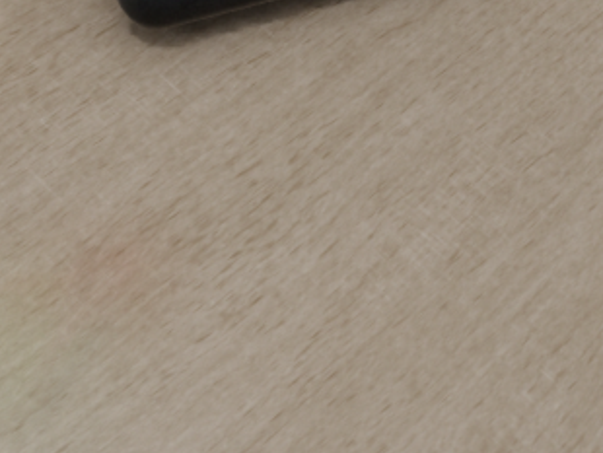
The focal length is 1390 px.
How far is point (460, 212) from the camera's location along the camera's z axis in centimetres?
59.1

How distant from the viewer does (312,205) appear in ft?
1.92

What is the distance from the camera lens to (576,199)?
0.60 metres

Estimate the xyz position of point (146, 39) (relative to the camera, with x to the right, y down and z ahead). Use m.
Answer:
(-0.069, -0.084, 0.621)

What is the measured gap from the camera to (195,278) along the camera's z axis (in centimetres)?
56.4

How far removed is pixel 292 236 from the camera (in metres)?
0.58

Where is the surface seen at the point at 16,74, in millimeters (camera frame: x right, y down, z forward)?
(-124, -66, 605)

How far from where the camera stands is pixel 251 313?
559mm

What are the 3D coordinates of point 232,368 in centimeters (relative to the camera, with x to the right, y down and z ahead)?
(-2.7, 5.5, 54.7)

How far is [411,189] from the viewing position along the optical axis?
23.40 inches

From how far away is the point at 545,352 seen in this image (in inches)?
22.13

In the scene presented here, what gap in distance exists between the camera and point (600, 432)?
547 mm
